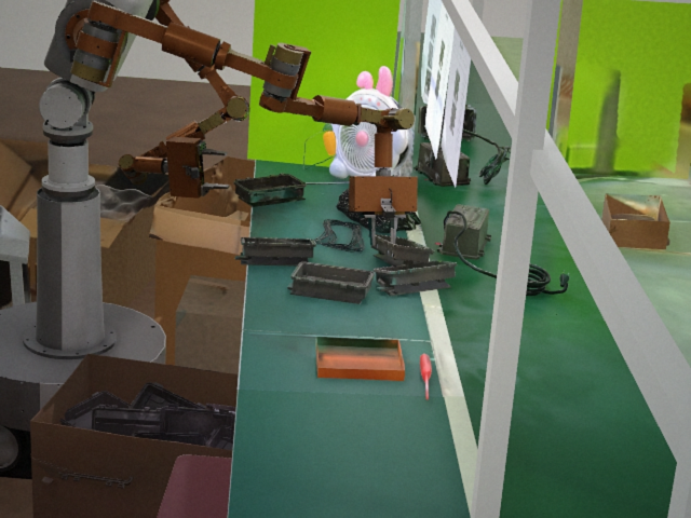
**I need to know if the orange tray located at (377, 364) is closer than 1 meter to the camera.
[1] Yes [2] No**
2

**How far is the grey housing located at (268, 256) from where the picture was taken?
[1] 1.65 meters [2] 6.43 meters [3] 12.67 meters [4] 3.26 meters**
4

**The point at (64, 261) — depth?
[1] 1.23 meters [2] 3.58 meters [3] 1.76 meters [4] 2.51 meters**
2

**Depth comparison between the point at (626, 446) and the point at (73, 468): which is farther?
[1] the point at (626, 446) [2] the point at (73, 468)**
2

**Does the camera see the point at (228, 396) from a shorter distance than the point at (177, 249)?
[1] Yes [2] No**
1

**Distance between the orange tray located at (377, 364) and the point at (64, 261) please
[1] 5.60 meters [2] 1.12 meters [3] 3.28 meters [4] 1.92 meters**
2

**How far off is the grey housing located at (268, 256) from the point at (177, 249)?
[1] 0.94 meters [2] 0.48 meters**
1

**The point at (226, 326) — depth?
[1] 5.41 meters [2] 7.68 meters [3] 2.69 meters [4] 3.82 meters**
4

